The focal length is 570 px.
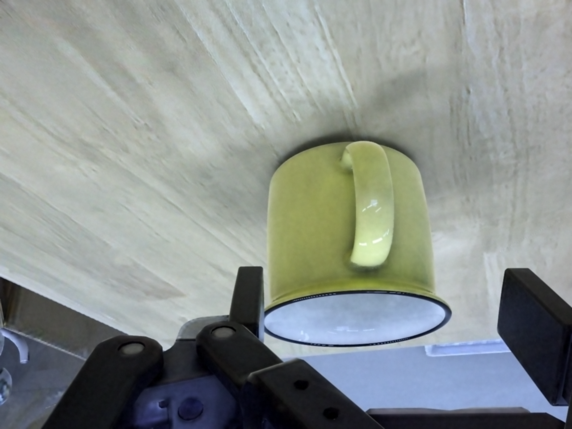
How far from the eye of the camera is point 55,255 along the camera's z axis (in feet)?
1.396

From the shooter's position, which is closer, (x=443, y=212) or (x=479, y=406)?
(x=443, y=212)

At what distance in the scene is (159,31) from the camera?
227 mm

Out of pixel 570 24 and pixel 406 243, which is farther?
pixel 406 243

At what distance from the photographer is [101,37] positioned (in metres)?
0.230

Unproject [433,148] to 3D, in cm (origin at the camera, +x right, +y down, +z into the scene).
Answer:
(7.8, -3.5, 30.3)

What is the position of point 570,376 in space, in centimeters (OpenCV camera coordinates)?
(6.5, 3.7, 13.1)

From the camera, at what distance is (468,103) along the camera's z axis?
270 millimetres

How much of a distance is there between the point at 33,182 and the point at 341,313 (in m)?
0.194

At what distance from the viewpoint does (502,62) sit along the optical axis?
245 mm

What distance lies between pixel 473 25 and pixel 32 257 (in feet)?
1.146

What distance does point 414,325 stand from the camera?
0.311m

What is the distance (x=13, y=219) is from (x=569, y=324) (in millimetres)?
342

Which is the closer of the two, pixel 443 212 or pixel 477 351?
pixel 443 212

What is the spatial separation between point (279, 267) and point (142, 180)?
105 mm

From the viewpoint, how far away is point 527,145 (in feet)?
0.991

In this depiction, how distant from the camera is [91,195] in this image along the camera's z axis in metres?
0.345
